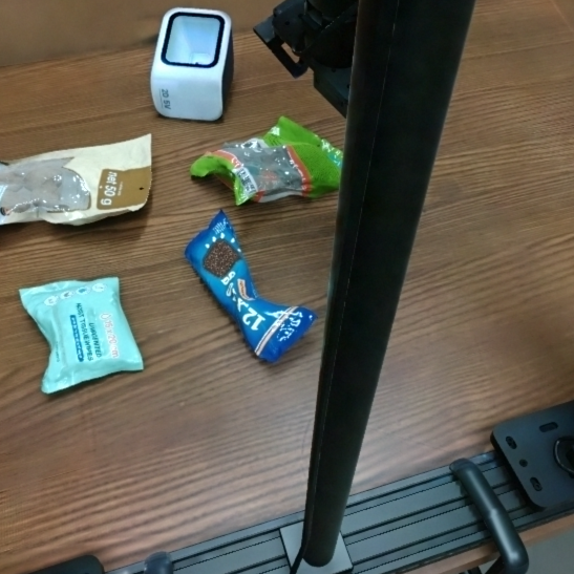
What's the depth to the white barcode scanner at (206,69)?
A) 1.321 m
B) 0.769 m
B
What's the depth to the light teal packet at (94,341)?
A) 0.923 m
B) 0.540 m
B
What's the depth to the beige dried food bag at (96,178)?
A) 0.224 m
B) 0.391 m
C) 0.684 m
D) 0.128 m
C
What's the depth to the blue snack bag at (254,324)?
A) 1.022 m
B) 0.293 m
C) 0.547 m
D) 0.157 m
C
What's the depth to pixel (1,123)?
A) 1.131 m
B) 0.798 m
B
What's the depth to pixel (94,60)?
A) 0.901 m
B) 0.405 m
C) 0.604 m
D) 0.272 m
A
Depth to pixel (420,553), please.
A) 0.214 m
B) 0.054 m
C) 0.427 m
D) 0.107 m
C
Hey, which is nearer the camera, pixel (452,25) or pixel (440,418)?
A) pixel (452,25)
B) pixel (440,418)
A
